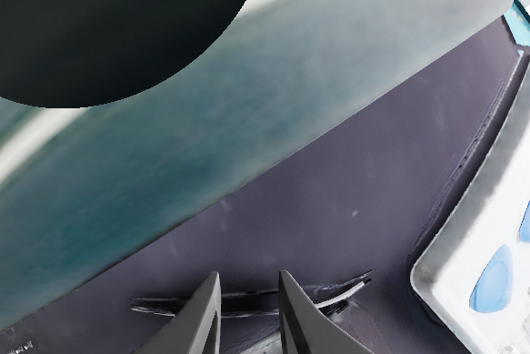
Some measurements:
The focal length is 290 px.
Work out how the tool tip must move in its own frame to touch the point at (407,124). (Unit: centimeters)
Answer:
7.3 centimetres to the right, 5.3 centimetres up, 3.7 centimetres forward.
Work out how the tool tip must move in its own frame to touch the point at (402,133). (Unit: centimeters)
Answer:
7.0 centimetres to the right, 4.9 centimetres up, 3.4 centimetres forward.
